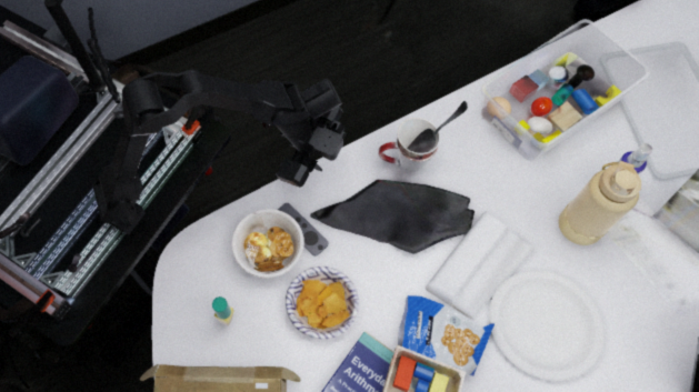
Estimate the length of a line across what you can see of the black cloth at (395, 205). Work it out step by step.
Real size: about 14.9 cm
Opposite edges: (384, 243), (402, 182)
Size in pixels = sqrt((402 - 384)^2 + (243 - 182)^2) = 64 px
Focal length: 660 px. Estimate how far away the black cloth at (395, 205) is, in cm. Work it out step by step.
Distance = focal length * real size / size in pixels = 660 * 14.9 / 64 = 153.7 cm
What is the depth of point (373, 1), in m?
2.72
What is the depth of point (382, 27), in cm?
265.9
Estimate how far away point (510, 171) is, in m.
1.50
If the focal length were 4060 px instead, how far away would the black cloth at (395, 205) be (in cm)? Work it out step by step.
Distance = focal length * real size / size in pixels = 4060 * 14.9 / 64 = 945.2 cm
